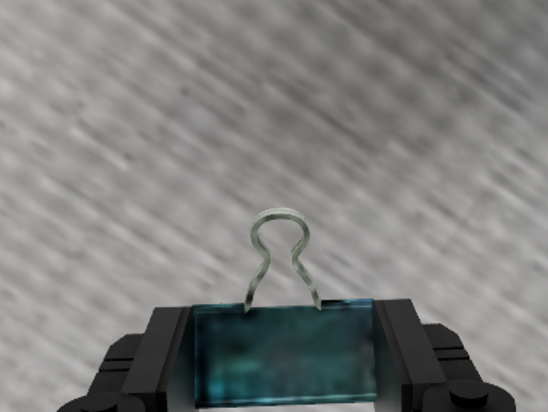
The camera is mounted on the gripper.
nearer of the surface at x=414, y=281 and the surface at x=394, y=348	the surface at x=394, y=348
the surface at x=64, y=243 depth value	23.4 cm
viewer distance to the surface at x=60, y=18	21.9 cm
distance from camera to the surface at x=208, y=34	22.0 cm
